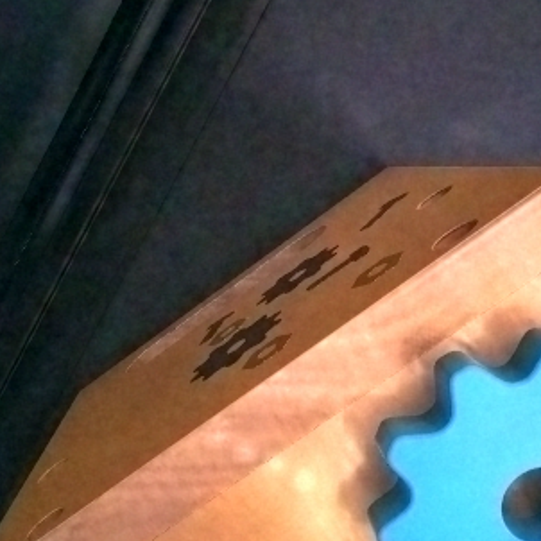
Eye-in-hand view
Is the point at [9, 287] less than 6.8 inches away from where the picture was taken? No.
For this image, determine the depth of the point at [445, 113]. About 9.8 inches.
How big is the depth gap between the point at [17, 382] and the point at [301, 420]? About 5.0 inches.
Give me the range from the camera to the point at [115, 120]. About 8.8 inches.
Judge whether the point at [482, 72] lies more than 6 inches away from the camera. Yes.
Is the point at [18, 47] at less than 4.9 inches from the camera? No.
